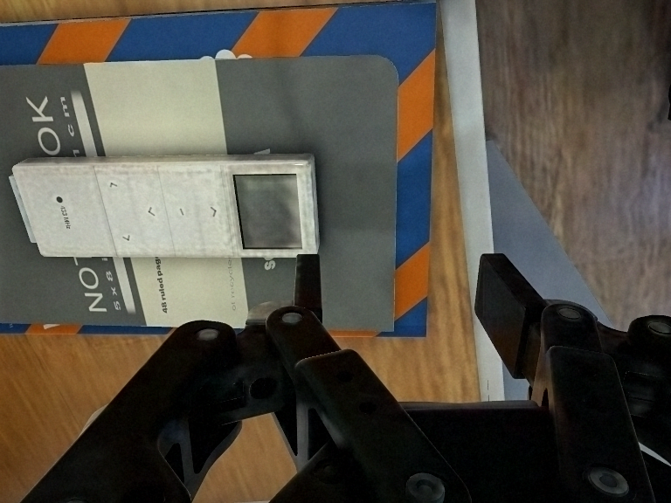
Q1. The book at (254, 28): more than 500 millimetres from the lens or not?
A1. no

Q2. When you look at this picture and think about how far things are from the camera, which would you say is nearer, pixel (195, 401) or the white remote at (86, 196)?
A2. pixel (195, 401)

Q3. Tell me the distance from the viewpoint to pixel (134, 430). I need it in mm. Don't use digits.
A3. eighty-seven millimetres

